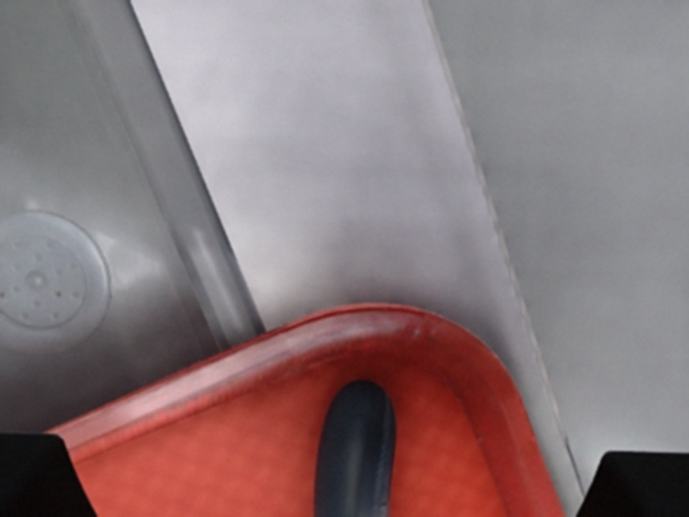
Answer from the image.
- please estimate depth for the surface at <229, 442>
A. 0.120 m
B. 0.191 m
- B.
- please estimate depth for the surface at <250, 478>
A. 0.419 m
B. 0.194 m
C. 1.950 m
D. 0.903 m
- B.
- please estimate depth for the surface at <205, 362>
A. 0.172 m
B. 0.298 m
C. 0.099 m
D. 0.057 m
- A.
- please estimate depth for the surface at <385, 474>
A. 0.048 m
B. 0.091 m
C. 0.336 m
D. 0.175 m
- D.
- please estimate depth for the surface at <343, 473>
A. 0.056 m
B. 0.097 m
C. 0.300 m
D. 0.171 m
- D.
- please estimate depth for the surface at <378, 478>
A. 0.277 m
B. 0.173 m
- B.
